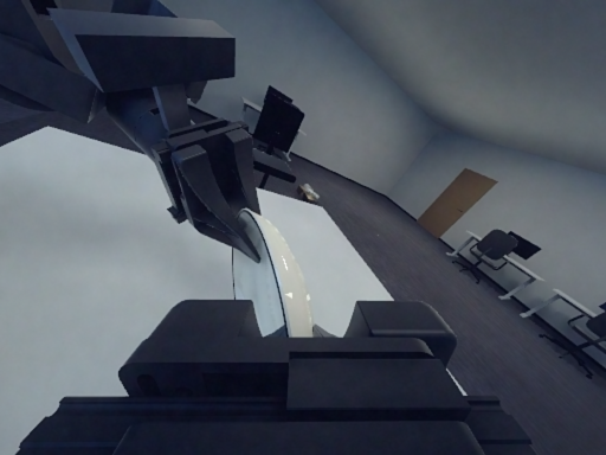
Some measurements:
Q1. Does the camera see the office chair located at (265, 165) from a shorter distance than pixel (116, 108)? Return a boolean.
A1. false

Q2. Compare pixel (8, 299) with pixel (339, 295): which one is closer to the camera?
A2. pixel (8, 299)

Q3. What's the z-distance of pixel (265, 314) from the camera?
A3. 8.3 inches

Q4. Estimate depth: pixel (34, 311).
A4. 7.7 inches

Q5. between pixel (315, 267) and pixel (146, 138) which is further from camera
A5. pixel (315, 267)

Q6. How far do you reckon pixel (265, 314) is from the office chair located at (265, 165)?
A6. 70.3 inches

